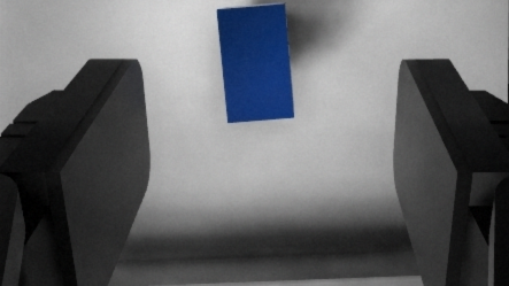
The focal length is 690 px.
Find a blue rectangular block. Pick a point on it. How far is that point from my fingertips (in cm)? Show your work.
Where the fingertips would meet: at (270, 131), depth ≈ 10.4 cm
Blue rectangular block: at (268, 47), depth ≈ 12.5 cm
Ahead = object depth − fingertip depth = 12.5 − 10.4 = 2.1 cm
Right of the fingertips ≈ -0.1 cm
Down from the fingertips ≈ -1.4 cm
Straight-line distance = √(ahead² + right² + down²) = √(2.1² + (-0.1)² + (-1.4)²) = 2.5 cm
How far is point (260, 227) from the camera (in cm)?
15.8
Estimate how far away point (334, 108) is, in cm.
15.4
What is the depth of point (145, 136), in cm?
10.9
